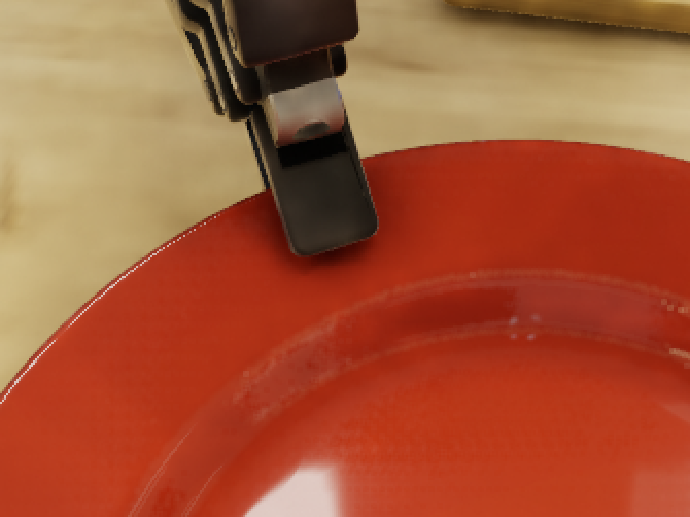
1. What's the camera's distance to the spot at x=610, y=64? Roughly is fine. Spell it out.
fourteen inches
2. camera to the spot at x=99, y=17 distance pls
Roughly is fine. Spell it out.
fifteen inches
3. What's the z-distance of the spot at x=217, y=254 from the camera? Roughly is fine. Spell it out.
eleven inches
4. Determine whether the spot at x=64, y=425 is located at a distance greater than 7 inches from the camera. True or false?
true
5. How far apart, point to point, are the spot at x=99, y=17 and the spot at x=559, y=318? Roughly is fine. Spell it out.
eight inches
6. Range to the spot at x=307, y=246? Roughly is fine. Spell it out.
eleven inches
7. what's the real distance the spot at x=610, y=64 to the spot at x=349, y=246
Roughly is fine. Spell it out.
five inches
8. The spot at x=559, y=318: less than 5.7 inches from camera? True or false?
false
